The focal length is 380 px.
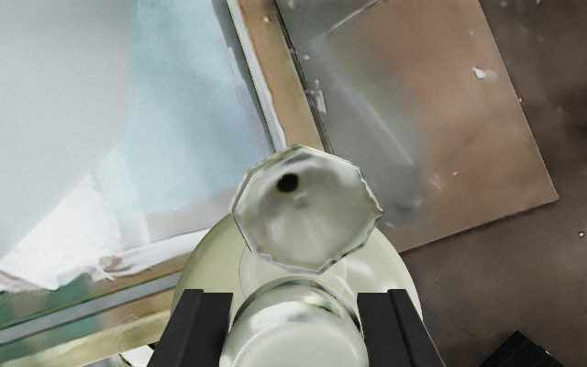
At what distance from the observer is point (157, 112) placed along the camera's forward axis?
409 mm

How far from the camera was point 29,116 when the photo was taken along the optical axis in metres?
0.406

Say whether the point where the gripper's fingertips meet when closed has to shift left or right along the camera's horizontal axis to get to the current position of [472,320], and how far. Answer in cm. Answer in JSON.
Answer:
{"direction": "right", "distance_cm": 18.8}

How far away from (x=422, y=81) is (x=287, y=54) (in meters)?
0.153

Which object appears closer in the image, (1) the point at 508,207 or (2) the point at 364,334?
(2) the point at 364,334

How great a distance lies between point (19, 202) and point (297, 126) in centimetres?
30.3

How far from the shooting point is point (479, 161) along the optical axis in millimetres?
408

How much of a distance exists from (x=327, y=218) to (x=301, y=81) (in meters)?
0.353

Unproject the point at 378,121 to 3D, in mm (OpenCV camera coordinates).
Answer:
(93, -68, 412)

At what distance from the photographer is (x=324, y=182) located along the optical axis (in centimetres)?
8.7

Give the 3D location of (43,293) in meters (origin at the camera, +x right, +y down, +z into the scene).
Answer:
(-0.257, 0.113, 0.387)

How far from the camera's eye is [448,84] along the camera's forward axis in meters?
0.416

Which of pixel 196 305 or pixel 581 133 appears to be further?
pixel 581 133

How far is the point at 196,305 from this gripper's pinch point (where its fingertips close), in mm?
26

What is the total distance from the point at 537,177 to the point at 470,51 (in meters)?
0.156

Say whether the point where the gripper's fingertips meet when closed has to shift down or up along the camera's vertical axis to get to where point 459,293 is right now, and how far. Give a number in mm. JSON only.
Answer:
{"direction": "down", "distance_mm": 79}

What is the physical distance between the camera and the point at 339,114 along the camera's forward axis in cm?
41.3

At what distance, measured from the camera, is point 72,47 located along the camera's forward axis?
415mm

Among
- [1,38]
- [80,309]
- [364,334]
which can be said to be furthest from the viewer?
[1,38]

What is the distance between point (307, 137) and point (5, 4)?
0.370 metres

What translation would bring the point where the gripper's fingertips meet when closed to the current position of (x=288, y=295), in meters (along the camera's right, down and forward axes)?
(-0.002, -0.012, -0.015)

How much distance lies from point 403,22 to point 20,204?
45.9 centimetres

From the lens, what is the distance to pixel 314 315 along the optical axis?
0.075 meters

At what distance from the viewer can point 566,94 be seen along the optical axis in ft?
1.378

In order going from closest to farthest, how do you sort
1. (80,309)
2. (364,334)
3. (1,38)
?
(364,334) < (80,309) < (1,38)

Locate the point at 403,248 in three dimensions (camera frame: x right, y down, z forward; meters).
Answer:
(0.116, 0.068, 0.398)

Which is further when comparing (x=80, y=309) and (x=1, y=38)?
(x=1, y=38)
